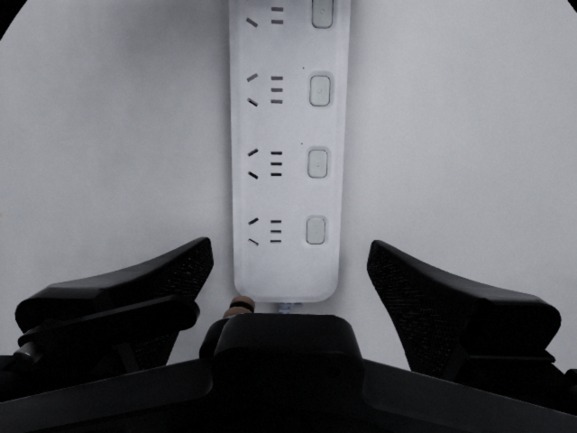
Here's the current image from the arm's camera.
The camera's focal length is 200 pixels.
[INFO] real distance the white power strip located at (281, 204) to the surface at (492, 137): 17 cm
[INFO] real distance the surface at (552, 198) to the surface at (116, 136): 34 cm
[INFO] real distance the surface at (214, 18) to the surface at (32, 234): 21 cm
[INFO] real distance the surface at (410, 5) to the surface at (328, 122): 11 cm
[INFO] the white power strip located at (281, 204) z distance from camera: 12 cm
